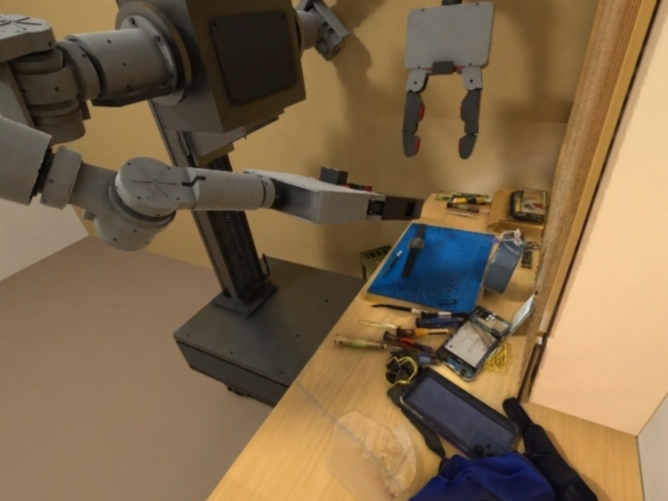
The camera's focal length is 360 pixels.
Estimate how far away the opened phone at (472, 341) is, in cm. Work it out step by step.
Physical size: about 7.7 cm
Endpoints: (457, 328), (491, 356)
Size in pixels = sqrt((491 - 457)^2 + (356 - 328)^2) = 44 px
Distance from the camera = focal length * physical size / size in pixels = 360 * 7.7 / 44 = 63.0 cm
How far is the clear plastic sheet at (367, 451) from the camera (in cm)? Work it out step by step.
Physical size: about 13.7 cm
Endpoints: (336, 420), (406, 489)
Size in pixels = sqrt((406 - 336)^2 + (489 - 420)^2) = 98 px
Distance from the camera = focal length * physical size / size in pixels = 360 * 13.7 / 98 = 50.3 cm
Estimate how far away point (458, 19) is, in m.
0.737
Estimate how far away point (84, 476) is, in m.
1.277
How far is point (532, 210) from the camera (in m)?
0.929
